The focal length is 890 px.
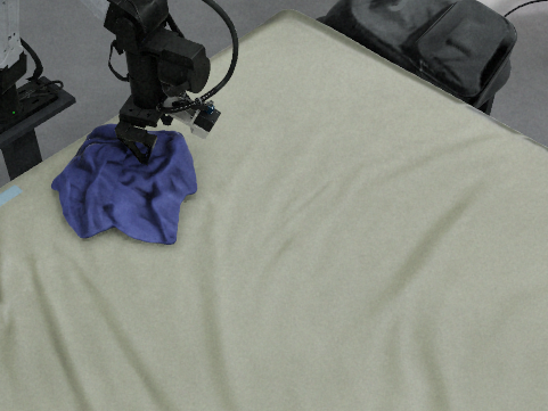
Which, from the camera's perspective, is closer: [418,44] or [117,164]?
[117,164]

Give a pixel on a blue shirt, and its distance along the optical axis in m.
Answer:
[88, 191], 1.456 m

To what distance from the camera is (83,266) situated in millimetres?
1424

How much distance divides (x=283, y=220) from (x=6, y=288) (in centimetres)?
45.7

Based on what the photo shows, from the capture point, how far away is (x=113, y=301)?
1.378m

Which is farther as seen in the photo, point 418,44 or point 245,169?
point 418,44

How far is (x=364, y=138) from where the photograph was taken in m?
1.631

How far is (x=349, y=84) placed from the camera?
1.732 meters

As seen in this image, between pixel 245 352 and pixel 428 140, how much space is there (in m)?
0.565

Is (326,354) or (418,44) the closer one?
(326,354)

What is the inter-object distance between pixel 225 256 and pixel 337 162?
292 millimetres

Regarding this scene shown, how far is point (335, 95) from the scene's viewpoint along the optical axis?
1.711m

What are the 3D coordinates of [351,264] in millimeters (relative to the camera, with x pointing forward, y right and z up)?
(1429, 125, -95)

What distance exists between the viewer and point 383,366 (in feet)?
4.270

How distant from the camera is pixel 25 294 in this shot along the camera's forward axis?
1.386 meters

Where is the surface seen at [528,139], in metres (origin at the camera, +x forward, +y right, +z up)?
(1.641, 0.472, 0.123)

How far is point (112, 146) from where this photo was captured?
1.499 m

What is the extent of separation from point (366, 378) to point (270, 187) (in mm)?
408
